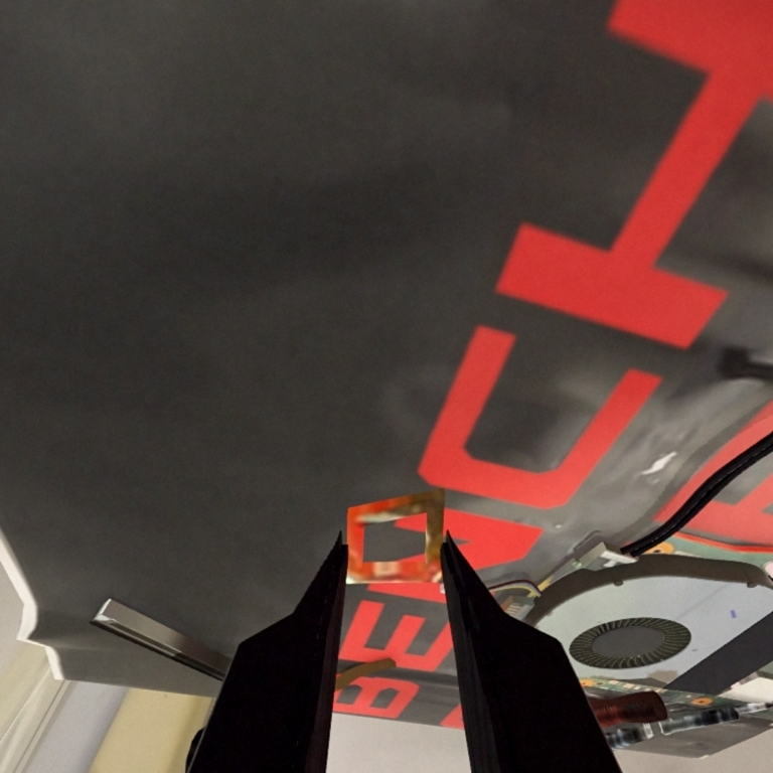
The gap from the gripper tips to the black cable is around 0.096m.
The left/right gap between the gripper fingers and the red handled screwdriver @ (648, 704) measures 0.126m to the right.
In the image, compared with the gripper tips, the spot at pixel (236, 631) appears lower.
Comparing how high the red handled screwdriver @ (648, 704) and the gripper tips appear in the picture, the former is lower.
